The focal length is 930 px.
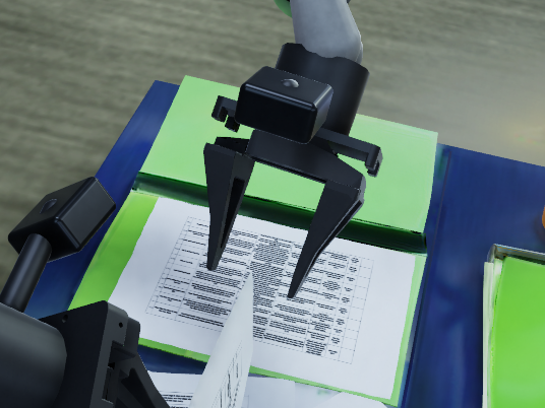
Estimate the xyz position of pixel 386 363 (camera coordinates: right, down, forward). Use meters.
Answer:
(0.124, 0.173, 1.015)

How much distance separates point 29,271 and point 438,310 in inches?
27.74

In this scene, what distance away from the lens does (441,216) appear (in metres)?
1.20

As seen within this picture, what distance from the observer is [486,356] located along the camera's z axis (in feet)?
3.37

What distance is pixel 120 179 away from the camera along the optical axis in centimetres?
119.6

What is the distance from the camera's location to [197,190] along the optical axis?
3.894 feet

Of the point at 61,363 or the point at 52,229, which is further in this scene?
the point at 52,229

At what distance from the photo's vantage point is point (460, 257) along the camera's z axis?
1145 mm

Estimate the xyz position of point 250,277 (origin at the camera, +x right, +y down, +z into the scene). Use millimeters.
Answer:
(-14, 48, 607)

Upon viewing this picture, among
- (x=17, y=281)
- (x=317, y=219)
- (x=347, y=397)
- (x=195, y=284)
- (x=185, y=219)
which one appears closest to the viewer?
(x=17, y=281)

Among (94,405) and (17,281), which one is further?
(17,281)

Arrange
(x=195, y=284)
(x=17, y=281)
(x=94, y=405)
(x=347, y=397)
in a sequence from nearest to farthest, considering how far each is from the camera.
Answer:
(x=94, y=405) < (x=17, y=281) < (x=347, y=397) < (x=195, y=284)

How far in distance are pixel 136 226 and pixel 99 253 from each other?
0.06 meters

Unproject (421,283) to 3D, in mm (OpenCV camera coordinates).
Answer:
(177, 95, 1109)

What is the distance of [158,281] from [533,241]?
47.4cm

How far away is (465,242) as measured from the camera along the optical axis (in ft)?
3.82

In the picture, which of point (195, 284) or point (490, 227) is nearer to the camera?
point (195, 284)

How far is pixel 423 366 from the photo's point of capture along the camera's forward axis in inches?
40.19

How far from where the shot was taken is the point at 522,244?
46.09 inches

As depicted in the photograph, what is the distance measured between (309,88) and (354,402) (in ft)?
1.86

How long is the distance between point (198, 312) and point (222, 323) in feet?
0.10

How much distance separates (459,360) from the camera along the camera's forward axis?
1031 millimetres

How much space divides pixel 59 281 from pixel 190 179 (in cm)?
23.0
